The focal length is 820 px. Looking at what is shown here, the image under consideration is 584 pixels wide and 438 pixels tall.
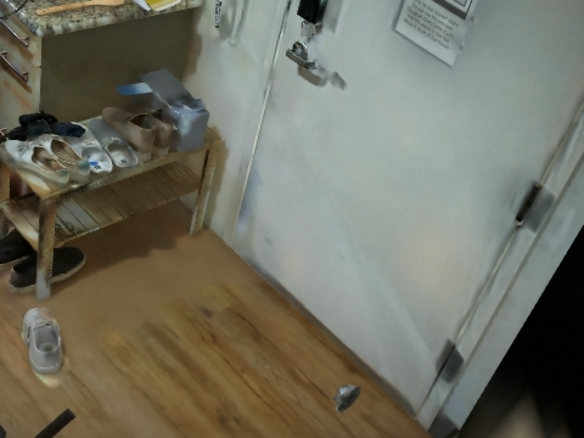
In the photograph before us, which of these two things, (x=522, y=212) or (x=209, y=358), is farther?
(x=209, y=358)

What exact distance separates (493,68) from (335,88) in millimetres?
548

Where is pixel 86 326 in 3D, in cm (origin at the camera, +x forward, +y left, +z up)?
(266.0, 66.1, -34.7)

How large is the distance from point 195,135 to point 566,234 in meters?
1.25

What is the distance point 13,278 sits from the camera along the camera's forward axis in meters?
2.65

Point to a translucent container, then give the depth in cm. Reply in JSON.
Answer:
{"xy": [194, 116], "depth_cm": 266.3}

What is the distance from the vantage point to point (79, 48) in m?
2.56

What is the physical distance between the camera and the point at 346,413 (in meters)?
2.63

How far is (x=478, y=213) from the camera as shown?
7.255ft

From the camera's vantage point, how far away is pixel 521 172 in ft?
6.81

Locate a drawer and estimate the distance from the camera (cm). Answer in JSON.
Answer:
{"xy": [11, 61], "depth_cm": 258.6}

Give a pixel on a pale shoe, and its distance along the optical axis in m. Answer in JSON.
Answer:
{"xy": [95, 125], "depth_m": 2.661}

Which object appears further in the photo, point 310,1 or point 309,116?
point 309,116

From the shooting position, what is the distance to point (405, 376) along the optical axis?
8.618 feet

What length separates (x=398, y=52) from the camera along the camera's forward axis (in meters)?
2.23

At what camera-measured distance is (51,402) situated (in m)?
2.42

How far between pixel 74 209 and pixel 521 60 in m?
1.52

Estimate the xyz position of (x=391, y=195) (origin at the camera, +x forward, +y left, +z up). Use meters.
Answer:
(2.418, -0.292, 0.070)

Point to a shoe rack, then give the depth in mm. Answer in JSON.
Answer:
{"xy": [77, 215], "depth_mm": 2717}

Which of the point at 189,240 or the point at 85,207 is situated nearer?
the point at 85,207

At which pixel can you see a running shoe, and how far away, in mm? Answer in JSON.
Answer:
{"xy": [48, 360], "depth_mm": 2457}

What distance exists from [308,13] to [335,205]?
1.968 ft
